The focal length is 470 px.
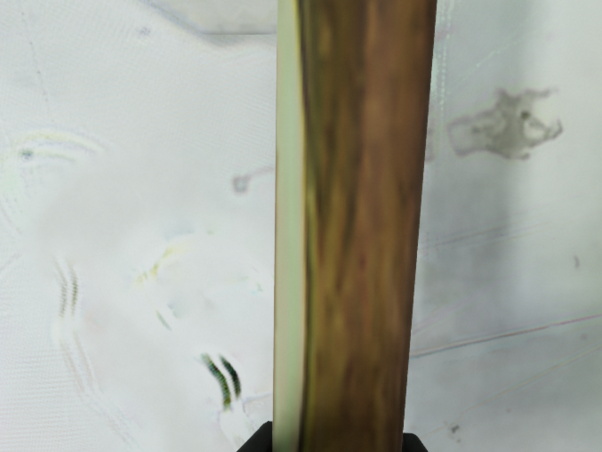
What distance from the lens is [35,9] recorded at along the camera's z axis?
0.151 m

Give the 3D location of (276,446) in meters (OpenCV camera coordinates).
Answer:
(-0.004, 0.040, 0.084)

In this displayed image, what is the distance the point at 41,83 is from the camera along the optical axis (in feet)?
0.504

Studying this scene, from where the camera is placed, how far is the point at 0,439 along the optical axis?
0.174 metres

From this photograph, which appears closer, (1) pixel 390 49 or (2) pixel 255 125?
(1) pixel 390 49

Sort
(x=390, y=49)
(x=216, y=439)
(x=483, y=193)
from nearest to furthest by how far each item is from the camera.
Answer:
(x=390, y=49), (x=483, y=193), (x=216, y=439)

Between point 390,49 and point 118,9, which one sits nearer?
point 390,49

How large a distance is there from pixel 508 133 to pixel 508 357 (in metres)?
0.070

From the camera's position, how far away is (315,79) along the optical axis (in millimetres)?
74

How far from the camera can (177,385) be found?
0.162 m

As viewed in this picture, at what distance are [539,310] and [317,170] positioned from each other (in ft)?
0.339

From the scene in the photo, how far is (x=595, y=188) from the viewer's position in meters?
0.134

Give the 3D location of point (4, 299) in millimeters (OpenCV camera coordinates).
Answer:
(-98, 25, 166)

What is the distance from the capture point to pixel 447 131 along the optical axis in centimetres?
13.8

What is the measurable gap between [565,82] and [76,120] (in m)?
0.146

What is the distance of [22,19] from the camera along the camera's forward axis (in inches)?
5.97
